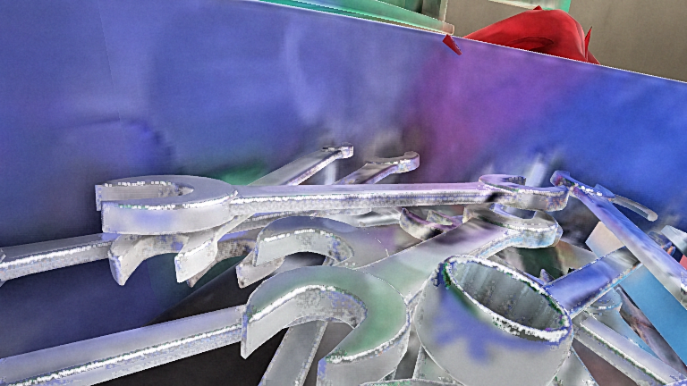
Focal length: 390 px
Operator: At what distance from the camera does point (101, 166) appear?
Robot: 92 millimeters
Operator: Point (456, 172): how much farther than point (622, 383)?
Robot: 111 millimeters
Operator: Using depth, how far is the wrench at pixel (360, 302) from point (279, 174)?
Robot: 79 millimeters
